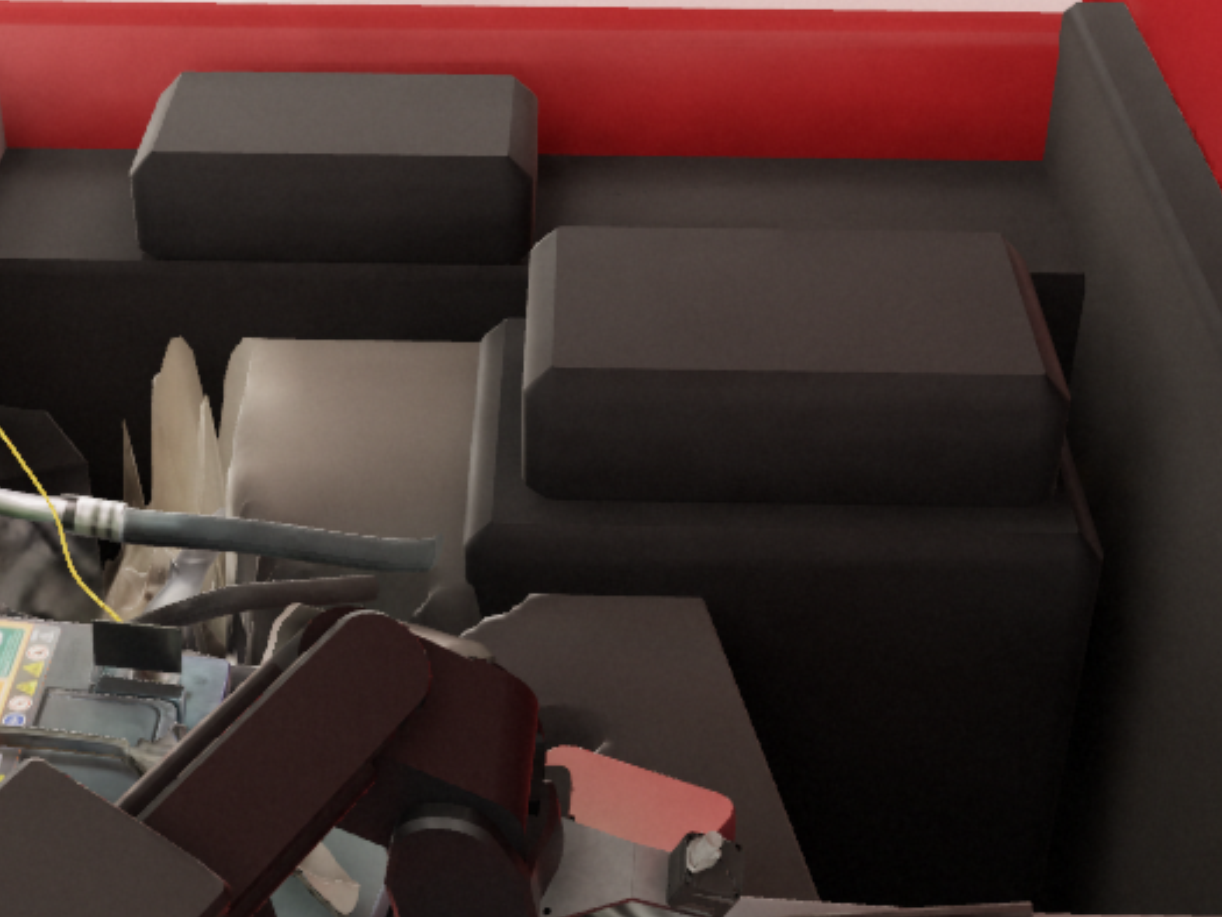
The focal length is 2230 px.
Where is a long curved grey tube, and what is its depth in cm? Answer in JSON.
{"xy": [317, 587], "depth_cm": 142.7}
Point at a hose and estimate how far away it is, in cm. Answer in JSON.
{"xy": [345, 557], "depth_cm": 147.1}
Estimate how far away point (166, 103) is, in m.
1.84
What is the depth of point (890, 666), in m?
1.56
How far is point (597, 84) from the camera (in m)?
1.92
